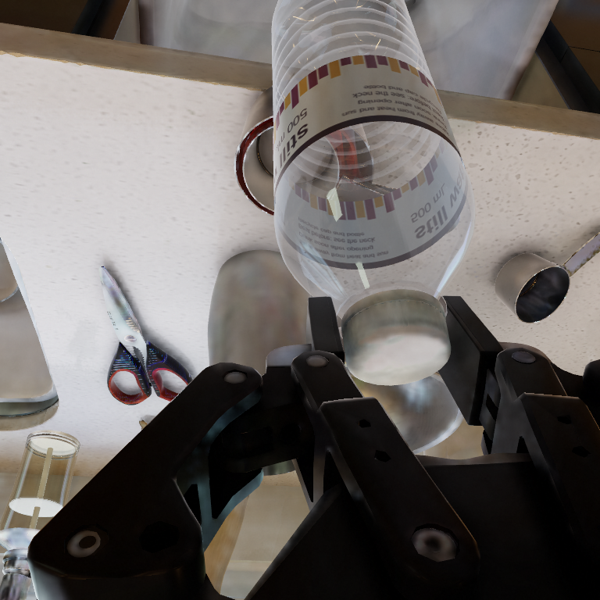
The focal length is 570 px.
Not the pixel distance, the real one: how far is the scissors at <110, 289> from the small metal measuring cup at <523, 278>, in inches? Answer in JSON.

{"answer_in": 13.4}

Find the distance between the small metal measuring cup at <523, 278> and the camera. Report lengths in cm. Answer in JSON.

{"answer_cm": 44.4}

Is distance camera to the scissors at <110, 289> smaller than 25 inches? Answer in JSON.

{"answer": true}

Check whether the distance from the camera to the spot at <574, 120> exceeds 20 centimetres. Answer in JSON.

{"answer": true}

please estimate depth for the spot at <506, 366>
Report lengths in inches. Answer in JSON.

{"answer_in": 4.9}

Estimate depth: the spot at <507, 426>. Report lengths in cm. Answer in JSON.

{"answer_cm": 11.6}

